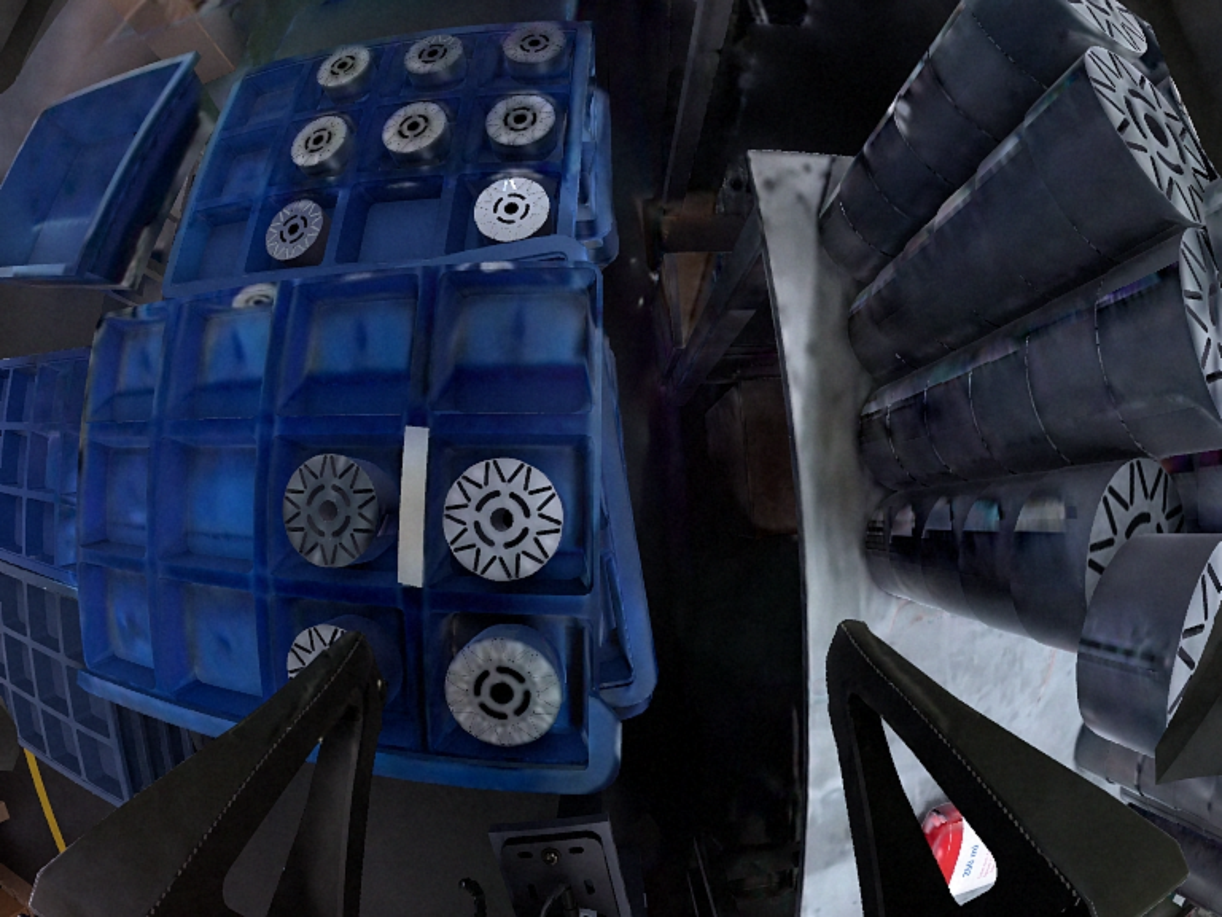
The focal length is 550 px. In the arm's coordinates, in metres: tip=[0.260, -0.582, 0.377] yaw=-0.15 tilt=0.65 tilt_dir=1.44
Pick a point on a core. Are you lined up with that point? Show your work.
Core: at (1101, 147)
Where the gripper would land if lowered straight down: (604, 548)
Error right in the picture ≈ 0.161 m
Error up in the picture ≈ 0.134 m
Picture right, in the arm's axes = (cos(yaw), sin(yaw)) = (cos(-0.15), sin(-0.15)) = (0.989, -0.149)
Picture up, in the arm's axes = (-sin(yaw), cos(yaw)) = (0.149, 0.989)
Move = error right × picture right + error up × picture up = 0.161 × (0.989, -0.149) + 0.134 × (0.149, 0.989) = (0.179, 0.109) m
Goal = tip + move = (0.260, -0.582) + (0.179, 0.109) = (0.439, -0.473) m
Distance to move = √(0.179² + 0.109²) = 0.210 m
Lined up (within 0.02 m)? 0.210 ≥ 0.02, so no
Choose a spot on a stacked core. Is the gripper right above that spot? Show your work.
Stacked core: at (906, 441)
Where the gripper would land if lowered straight down: (604, 548)
Error right in the picture ≈ 0.169 m
Error up in the picture ≈ 0.060 m
Picture right, in the arm's axes = (cos(yaw), sin(yaw)) = (cos(-0.15), sin(-0.15)) = (0.989, -0.149)
Picture up, in the arm's axes = (-sin(yaw), cos(yaw)) = (0.149, 0.989)
Move = error right × picture right + error up × picture up = 0.169 × (0.989, -0.149) + 0.060 × (0.149, 0.989) = (0.176, 0.034) m
Goal = tip + move = (0.260, -0.582) + (0.176, 0.034) = (0.436, -0.548) m
Distance to move = √(0.176² + 0.034²) = 0.179 m
Lined up (within 0.02 m)? 0.179 ≥ 0.02, so no
